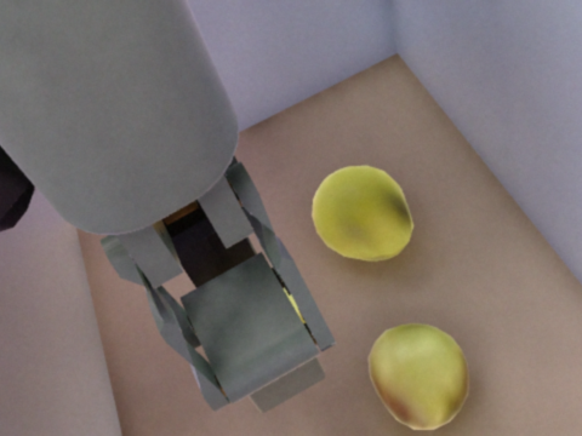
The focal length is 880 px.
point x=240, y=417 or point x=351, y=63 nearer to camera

point x=240, y=417

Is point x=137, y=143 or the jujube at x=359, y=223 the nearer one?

point x=137, y=143

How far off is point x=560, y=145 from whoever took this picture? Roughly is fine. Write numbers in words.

twenty-eight centimetres

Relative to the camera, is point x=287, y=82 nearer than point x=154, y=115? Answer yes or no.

no

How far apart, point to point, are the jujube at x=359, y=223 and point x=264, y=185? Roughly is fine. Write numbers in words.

eight centimetres

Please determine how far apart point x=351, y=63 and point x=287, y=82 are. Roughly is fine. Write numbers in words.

three centimetres

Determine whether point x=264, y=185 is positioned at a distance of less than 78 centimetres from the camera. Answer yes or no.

yes

